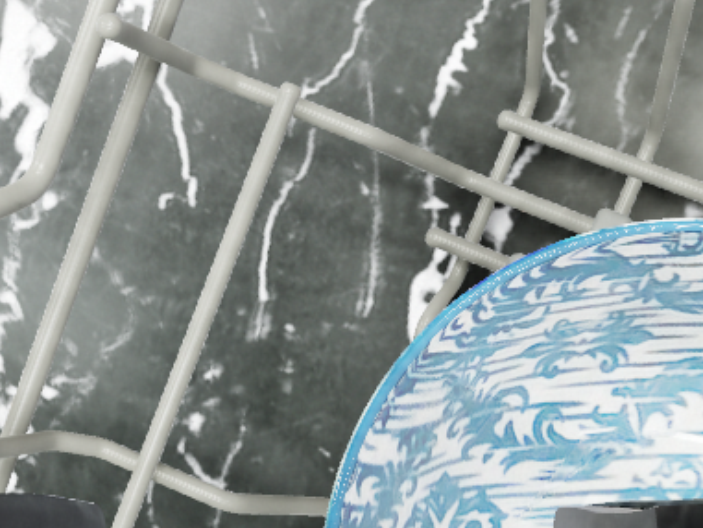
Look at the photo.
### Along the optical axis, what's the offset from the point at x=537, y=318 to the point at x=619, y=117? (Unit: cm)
It's 5.9 cm farther away.

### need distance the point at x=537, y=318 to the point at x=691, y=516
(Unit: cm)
11.2 cm or so.

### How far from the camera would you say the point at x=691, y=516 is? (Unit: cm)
7.7 cm from the camera.

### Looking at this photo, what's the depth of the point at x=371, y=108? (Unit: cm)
Looks like 26.8 cm.

